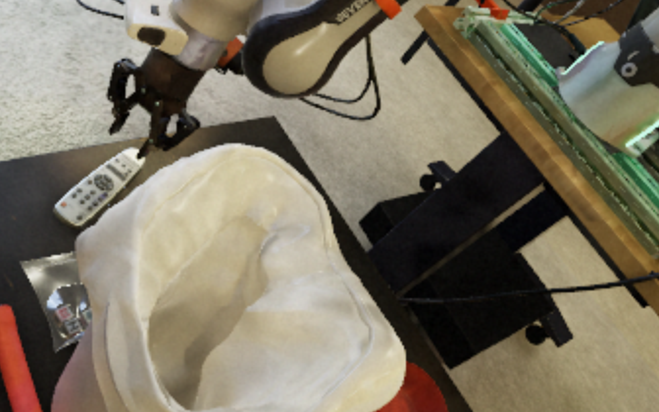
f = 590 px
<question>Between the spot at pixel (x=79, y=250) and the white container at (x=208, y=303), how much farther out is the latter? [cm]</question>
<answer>About 10.1 centimetres.</answer>
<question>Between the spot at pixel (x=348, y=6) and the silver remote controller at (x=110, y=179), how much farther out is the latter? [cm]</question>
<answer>About 23.6 centimetres.</answer>
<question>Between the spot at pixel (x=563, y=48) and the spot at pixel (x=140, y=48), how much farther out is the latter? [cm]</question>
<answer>About 47.4 centimetres.</answer>
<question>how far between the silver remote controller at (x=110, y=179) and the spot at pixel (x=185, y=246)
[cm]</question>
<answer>About 38.1 centimetres.</answer>
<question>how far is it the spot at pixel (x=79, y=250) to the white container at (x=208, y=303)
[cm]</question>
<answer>About 15.4 centimetres.</answer>
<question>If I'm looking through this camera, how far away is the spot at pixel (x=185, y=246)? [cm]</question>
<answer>About 49.3 centimetres.</answer>
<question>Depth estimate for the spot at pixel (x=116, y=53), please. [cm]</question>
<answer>About 154.8 centimetres.</answer>
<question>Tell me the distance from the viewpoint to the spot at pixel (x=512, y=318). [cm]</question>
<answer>About 156.1 centimetres.</answer>
